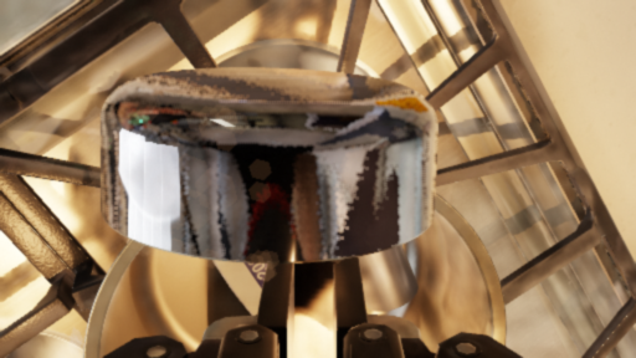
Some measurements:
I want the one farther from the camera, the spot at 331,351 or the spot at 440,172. the spot at 440,172
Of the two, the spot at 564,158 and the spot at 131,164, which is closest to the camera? the spot at 131,164
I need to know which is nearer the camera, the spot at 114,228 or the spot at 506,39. the spot at 114,228
